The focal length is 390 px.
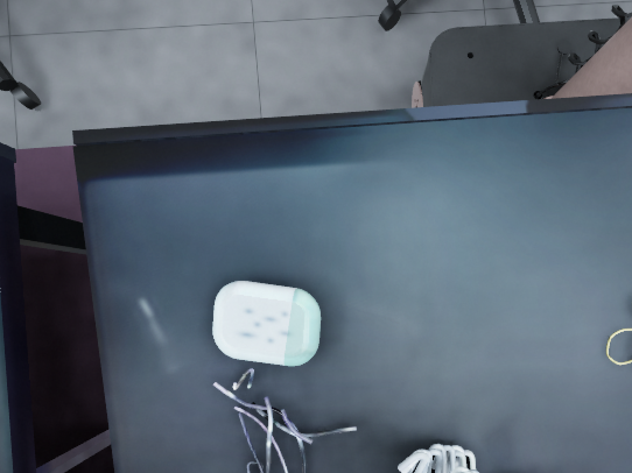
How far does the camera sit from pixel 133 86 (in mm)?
1119

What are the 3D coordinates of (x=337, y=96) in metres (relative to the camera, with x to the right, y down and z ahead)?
(0.090, -0.341, 1.049)

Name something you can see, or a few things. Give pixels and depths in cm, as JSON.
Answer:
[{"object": "white earbud case", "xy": [253, 322], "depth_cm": 21.8}]

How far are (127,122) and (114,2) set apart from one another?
0.31 metres

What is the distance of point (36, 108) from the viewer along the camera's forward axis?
1140 mm

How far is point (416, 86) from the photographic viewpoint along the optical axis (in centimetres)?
90.1

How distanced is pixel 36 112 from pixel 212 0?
52.0 centimetres

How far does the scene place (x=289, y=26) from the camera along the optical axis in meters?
1.09

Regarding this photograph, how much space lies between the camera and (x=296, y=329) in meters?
0.21

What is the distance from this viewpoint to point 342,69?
1058mm

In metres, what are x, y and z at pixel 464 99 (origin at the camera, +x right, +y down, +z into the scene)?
(0.311, -0.255, 0.749)

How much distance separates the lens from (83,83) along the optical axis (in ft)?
3.73

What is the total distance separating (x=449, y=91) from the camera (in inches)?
29.74
